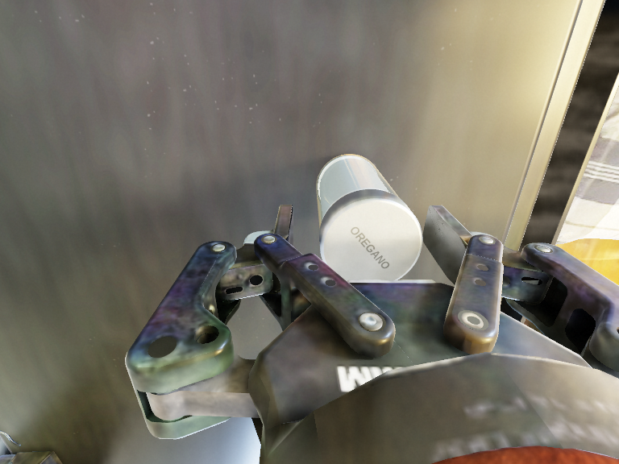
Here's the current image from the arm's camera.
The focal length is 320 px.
### You're looking through the wrist camera. How would you move to aim straight at pixel [123, 457]? Answer in a sentence.
Along its own axes, the gripper should go toward pixel [123, 457] by 23.5 cm to the left and 31.6 cm down.

### How far in front of the end effector tip, along its axis, is pixel [136, 109]? Answer in a sentence.
Moving straight along its axis, the tool tip reaches the level of pixel [136, 109] after 5.2 cm.

### Give me the in-plane correction for aiming the gripper at pixel [136, 109]. Answer in a sentence.
You point straight at pixel [136, 109] after moving 13.3 cm to the left and 5.1 cm up.

### The distance from the gripper fingertips to pixel [65, 308] is what? Tell me briefly.
The separation between the fingertips and pixel [65, 308] measures 25.6 cm.

### Would pixel [123, 457] remain out ahead of the end effector after it moves 8.6 cm forward? Reply YES or NO.
NO.

